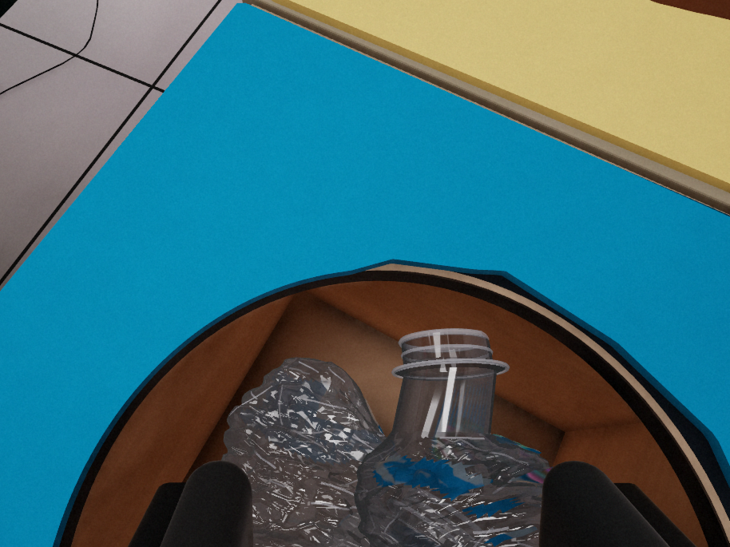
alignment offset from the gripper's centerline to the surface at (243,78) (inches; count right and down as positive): -0.9, -2.5
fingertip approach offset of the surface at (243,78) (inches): 0.6
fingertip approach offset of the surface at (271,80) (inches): 0.6
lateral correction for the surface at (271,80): left
